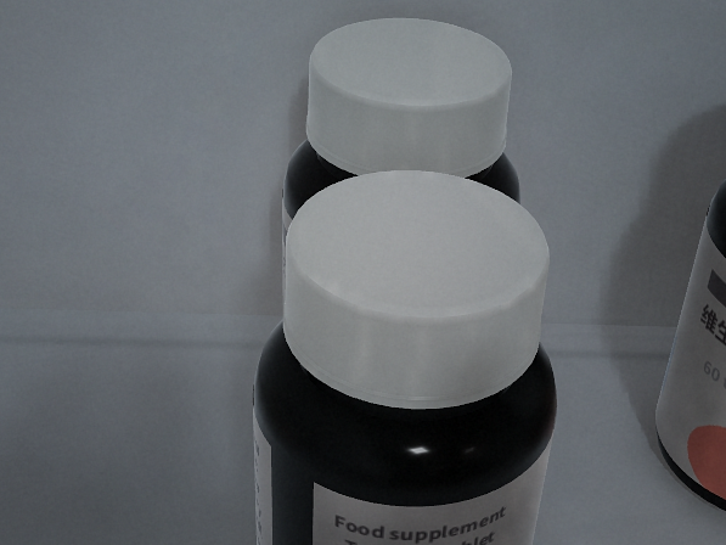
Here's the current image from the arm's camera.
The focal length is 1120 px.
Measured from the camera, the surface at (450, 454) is 0.195 m away.
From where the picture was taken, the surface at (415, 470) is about 0.194 m away.
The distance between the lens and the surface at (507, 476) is 0.201 m.
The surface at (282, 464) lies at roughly 0.206 m from the camera.
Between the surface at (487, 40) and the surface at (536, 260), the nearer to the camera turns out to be the surface at (536, 260).
